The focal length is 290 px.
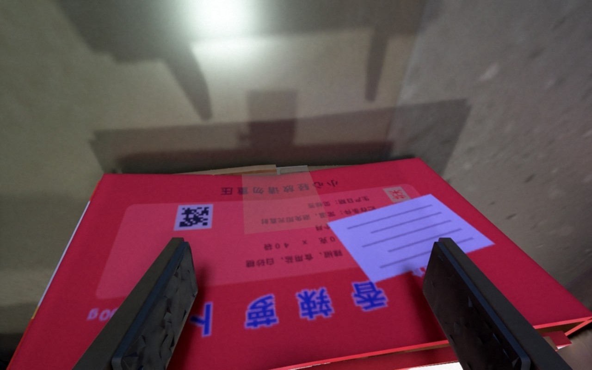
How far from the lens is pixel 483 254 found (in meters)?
0.136

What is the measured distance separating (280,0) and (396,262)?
132 mm

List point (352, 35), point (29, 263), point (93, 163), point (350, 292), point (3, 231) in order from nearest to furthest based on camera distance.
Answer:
point (350, 292), point (352, 35), point (93, 163), point (3, 231), point (29, 263)

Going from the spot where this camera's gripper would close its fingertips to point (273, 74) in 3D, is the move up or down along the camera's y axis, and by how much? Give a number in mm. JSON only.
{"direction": "up", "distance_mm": 89}

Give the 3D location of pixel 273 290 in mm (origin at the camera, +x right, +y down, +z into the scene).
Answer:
(-10, 46, 125)

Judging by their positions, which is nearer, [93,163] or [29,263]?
[93,163]

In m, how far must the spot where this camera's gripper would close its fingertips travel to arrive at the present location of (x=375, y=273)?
0.041

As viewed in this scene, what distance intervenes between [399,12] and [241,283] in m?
0.150

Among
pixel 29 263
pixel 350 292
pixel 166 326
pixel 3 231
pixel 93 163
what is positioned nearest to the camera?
pixel 166 326

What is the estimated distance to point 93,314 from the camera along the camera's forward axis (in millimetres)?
113

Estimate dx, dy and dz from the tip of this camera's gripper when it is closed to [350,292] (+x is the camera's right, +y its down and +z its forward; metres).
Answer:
(0.018, 0.016, 0.018)

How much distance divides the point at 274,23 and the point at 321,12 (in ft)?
0.075

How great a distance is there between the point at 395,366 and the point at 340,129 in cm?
13.1

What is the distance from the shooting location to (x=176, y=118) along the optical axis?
16.1 centimetres

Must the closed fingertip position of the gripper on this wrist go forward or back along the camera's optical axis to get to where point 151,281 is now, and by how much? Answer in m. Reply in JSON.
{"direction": "back", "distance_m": 0.024}

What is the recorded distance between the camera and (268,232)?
0.497 feet

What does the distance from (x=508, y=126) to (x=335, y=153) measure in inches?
5.09

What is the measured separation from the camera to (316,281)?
0.128m

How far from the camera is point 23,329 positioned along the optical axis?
0.973ft

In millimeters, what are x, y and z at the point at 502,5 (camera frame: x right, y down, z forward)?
(106, -93, 147)

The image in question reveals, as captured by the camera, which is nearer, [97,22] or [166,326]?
[166,326]

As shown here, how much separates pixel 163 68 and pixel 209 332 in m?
0.123

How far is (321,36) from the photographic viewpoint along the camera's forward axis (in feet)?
0.470

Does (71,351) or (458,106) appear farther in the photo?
(458,106)

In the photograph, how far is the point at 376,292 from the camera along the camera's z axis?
0.123m

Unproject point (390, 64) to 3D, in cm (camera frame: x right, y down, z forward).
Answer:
(5.3, -6.7, 16.0)

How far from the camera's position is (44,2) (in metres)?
0.117
